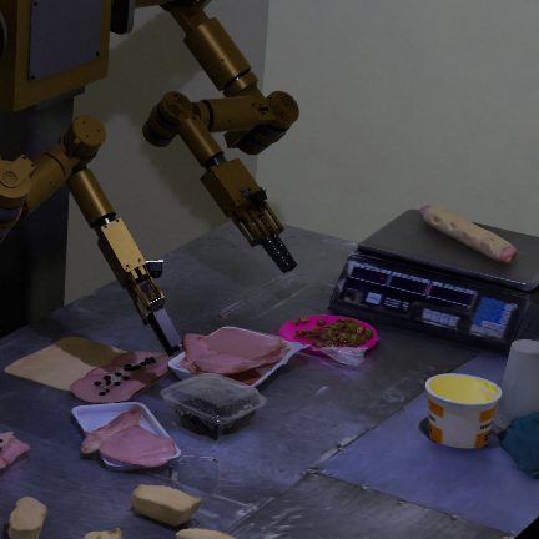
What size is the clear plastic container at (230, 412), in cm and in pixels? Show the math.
True size ~ 15.4 cm
Edges: (166, 388), (253, 422)
Apparent size = sqrt((253 - 166)**2 + (422 - 388)**2) = 93 px
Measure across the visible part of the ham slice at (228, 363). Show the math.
True size ~ 12.4 cm
Edges: (192, 363), (264, 363)
Apparent size = 264 - 192 = 72 px
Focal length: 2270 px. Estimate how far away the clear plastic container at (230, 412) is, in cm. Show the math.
Distance from the camera = focal length * true size / apparent size = 2270 * 15.4 / 93 = 375.9 cm
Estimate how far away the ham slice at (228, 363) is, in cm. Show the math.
Distance from the camera = focal length * true size / apparent size = 2270 * 12.4 / 72 = 390.9 cm
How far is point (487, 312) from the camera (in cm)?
411.9
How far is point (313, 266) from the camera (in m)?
4.474
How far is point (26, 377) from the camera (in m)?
3.907
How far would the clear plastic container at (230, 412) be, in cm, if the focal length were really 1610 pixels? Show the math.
Distance from the camera = focal length * true size / apparent size = 1610 * 15.4 / 93 = 266.6 cm
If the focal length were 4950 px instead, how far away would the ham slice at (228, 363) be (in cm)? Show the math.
Distance from the camera = focal length * true size / apparent size = 4950 * 12.4 / 72 = 852.5 cm
